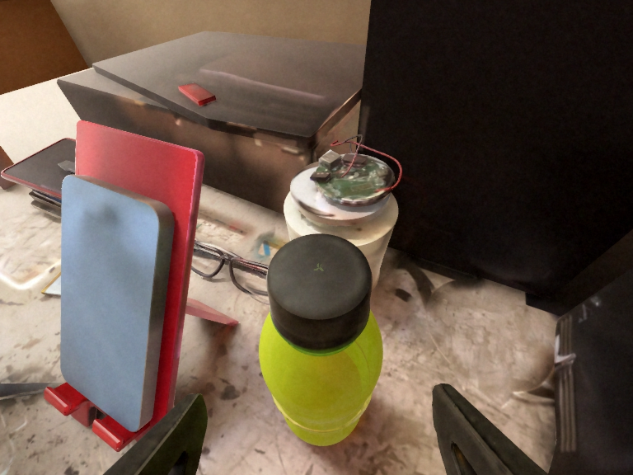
which is deeper the red-edged phone at <36, 174> or the green circuit board at <356, 189>
a: the red-edged phone b: the green circuit board
Answer:
a
which is deeper the red phone stand at <135, 169> or the point at <551, 270>
a: the red phone stand at <135, 169> b: the point at <551, 270>
Answer:
b
which is deeper the white disc at <334, 217> or the blue-grey phone at <112, 296>
a: the white disc b: the blue-grey phone
Answer:
a
